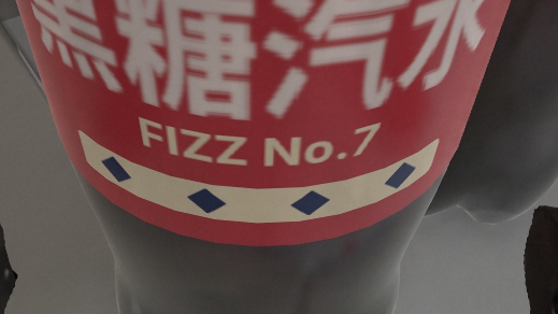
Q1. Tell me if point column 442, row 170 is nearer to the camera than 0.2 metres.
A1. yes

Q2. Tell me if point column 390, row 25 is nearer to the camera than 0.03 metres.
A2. no

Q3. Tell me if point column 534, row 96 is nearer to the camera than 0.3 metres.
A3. yes

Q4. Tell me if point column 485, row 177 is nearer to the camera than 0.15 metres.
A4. no

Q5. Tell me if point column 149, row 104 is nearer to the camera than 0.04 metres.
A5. no

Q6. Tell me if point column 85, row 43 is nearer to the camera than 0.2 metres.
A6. yes

